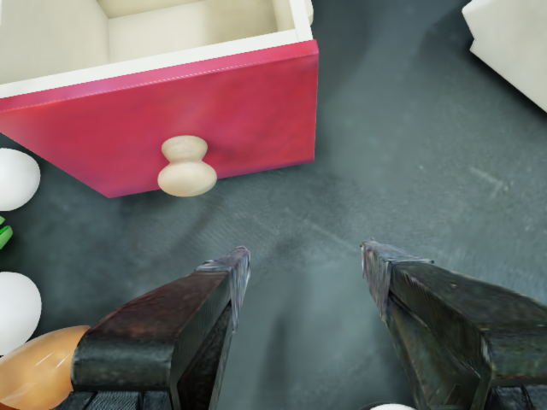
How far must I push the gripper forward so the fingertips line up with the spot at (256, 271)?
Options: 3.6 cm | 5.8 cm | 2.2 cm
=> 3.6 cm
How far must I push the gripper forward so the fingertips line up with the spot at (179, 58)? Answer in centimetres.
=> 0.9 cm
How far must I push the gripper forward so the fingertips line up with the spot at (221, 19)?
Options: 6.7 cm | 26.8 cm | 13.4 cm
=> 13.4 cm
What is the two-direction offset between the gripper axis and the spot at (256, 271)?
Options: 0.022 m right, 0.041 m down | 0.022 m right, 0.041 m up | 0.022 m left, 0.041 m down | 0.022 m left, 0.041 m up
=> 0.022 m left, 0.041 m down
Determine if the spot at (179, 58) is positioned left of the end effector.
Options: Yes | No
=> Yes
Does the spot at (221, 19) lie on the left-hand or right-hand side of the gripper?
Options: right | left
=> left
